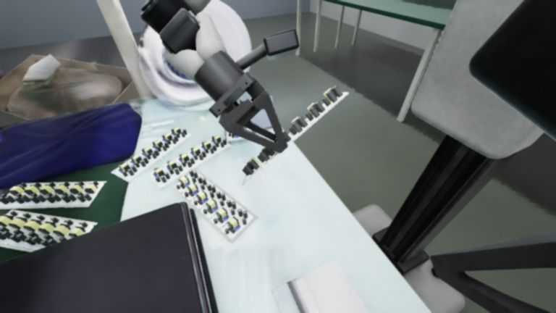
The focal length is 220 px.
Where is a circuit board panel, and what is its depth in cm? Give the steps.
Location: (195, 159)
Endpoints: (152, 182), (223, 138)
Size in pixels = √((223 - 152)² + (182 - 138)²) = 84 px
Physical size ≈ 18.8 cm
Depth = focal length × physical size / size in pixels = 220 × 18.8 / 84 = 49.2 cm
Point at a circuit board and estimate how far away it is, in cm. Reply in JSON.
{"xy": [314, 110], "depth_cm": 29.2}
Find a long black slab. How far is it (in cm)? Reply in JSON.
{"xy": [205, 300], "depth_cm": 26.7}
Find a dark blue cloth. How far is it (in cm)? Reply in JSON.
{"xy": [119, 131], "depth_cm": 59.2}
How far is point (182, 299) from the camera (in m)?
0.255
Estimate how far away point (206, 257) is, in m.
0.346
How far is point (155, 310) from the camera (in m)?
0.247
